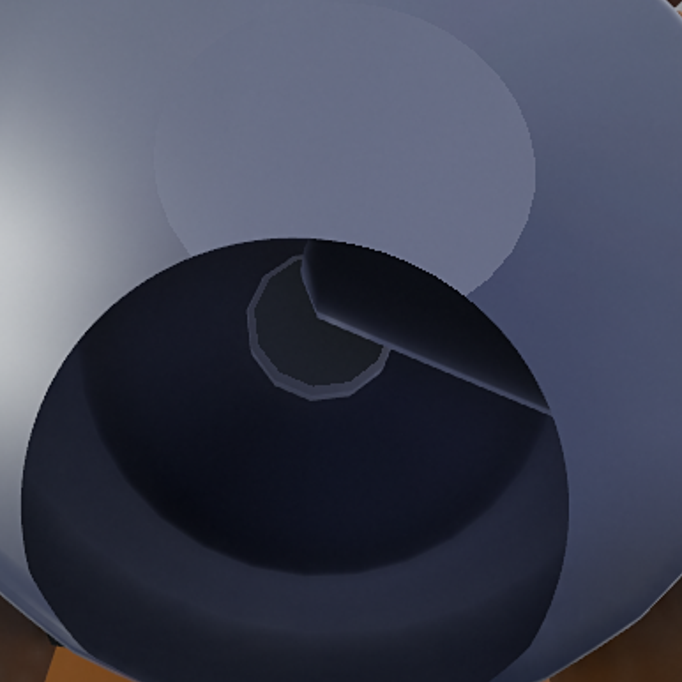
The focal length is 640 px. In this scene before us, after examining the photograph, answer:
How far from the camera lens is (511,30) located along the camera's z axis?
2.0 cm

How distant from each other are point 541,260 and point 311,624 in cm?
1.5

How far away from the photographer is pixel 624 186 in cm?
1.9

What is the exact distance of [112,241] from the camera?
0.057 ft

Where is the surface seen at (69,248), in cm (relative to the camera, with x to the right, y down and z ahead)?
(-0.8, -0.3, 1.7)

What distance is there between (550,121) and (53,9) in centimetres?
1.8

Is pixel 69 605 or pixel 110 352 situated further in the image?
pixel 110 352

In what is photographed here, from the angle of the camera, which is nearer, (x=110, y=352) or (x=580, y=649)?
(x=580, y=649)

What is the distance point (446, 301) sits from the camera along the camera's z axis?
0.060 feet

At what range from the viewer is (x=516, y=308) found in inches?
0.69

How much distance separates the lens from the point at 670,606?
0.031 meters

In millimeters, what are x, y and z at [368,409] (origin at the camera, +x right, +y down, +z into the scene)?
(2, 4, 38)

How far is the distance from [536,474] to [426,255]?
0.020 meters

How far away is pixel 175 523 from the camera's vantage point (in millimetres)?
34

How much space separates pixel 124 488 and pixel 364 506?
0.014 m

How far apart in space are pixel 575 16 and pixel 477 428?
24 mm

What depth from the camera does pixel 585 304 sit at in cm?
1.8

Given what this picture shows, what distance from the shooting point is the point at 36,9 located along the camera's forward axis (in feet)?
0.064

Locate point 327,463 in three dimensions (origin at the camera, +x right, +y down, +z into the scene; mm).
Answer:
(-1, 7, 37)
